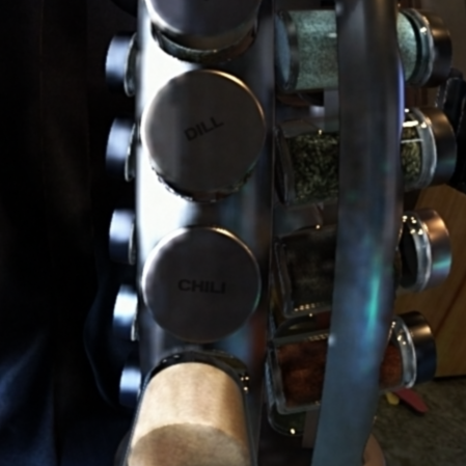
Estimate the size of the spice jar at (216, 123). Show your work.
True size ≈ 4.4 cm
Opposite edges: (147, 158), (259, 102)
Apparent size = √((259 − 147)² + (158 − 102)²) = 125 px
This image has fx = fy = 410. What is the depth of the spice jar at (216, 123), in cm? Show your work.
Distance from the camera = focal length × true size ÷ apparent size = 410 × 4.4 ÷ 125 = 14.4 cm
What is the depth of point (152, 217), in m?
0.178
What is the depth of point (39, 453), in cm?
24.1
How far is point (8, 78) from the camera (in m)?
0.264
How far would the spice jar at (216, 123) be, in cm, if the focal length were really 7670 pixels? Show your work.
Distance from the camera = focal length × true size ÷ apparent size = 7670 × 4.4 ÷ 125 = 270.0 cm
